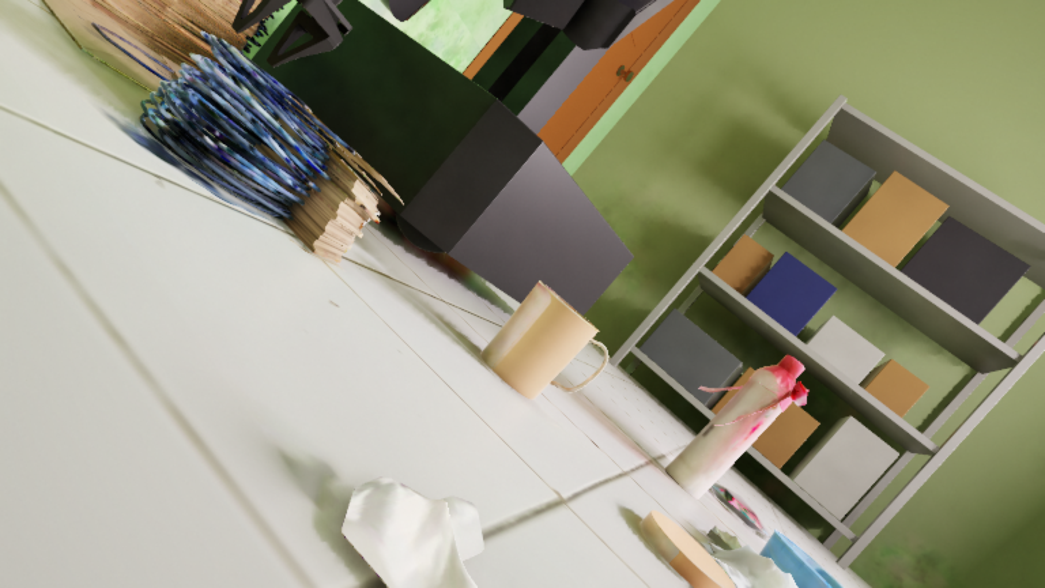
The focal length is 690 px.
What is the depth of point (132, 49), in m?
0.732
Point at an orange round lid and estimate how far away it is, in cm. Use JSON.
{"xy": [695, 562], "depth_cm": 54.6}
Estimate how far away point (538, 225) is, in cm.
107.9
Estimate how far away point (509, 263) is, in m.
1.090
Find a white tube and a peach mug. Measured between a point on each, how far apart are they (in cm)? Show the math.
White tube: at (719, 440), depth ≈ 99.8 cm
Peach mug: at (542, 350), depth ≈ 69.0 cm
Difference in the image plane ≈ 30.8 cm
Depth difference = 99.8 - 69.0 = 30.8 cm
Straight-line distance = √(difference in the image plane² + depth difference²) = √(30.8² + 30.8²) = 43.6 cm
